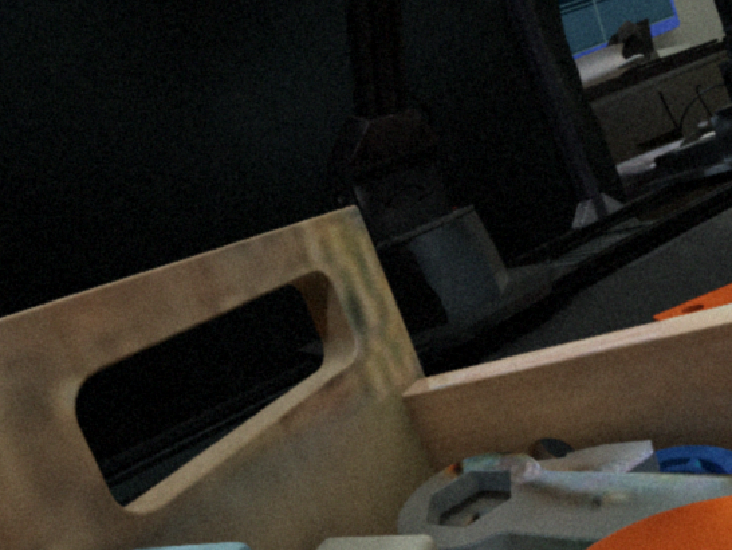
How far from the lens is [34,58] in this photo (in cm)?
54.7

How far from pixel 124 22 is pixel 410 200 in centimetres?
36.2

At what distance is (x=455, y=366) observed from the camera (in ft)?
1.418

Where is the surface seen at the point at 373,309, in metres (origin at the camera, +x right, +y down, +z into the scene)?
(0.003, 0.010, 0.171)

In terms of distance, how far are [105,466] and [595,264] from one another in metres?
0.458

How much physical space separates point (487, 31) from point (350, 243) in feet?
2.111

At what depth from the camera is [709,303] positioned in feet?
1.056

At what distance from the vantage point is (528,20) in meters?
0.715

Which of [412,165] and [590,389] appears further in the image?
[412,165]

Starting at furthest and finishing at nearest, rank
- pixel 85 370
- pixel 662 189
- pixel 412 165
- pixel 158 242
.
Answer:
pixel 662 189 → pixel 158 242 → pixel 412 165 → pixel 85 370

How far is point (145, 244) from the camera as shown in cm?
57.6

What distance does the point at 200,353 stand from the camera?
609 millimetres

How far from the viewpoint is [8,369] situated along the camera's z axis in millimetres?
93

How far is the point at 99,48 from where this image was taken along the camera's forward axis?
1.935 feet

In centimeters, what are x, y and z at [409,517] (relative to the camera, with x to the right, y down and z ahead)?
(1.0, 5.5, 13.3)

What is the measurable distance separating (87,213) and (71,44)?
0.163 m

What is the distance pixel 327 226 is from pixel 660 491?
0.104m

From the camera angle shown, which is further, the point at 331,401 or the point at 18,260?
the point at 18,260

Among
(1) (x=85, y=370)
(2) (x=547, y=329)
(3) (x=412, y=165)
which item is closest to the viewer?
(1) (x=85, y=370)

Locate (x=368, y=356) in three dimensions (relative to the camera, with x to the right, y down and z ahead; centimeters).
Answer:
(0.1, 2.3, 16.3)

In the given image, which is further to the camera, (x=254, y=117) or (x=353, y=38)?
(x=254, y=117)

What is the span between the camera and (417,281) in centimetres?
44.7

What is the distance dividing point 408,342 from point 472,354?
11.02 inches
